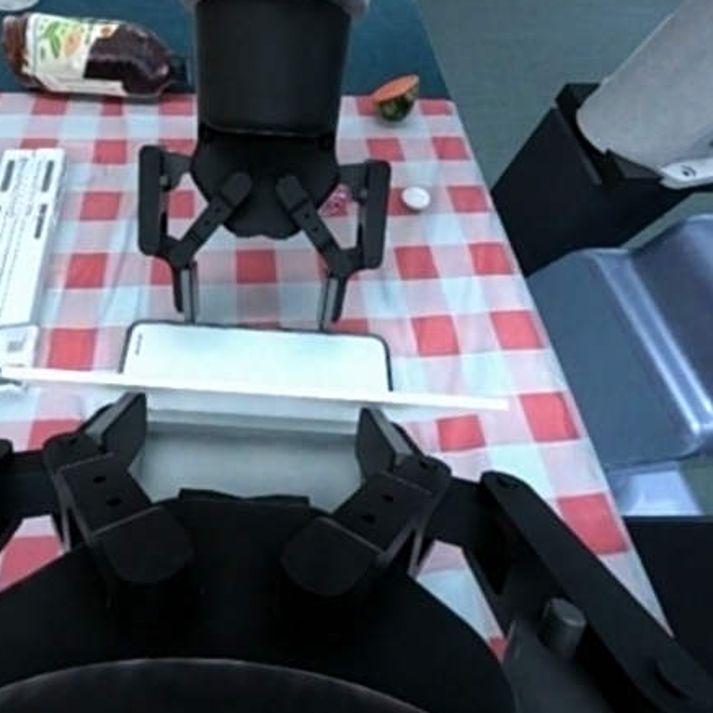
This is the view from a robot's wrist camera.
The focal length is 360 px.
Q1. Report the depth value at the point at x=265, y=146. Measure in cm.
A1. 18.4 centimetres

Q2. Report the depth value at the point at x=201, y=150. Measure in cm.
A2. 17.6 centimetres

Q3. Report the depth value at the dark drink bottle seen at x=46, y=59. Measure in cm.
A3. 31.3 centimetres

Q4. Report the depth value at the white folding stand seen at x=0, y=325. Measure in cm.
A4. 22.7 centimetres

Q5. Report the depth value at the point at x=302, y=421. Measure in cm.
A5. 24.5 centimetres

